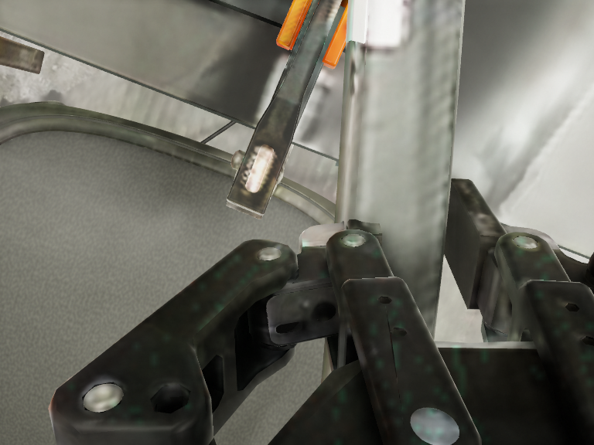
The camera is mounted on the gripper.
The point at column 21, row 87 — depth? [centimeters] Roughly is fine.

101 centimeters or so.

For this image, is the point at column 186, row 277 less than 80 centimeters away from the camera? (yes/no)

Yes.

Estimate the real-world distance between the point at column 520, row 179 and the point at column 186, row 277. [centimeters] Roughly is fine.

It's about 38 centimeters.

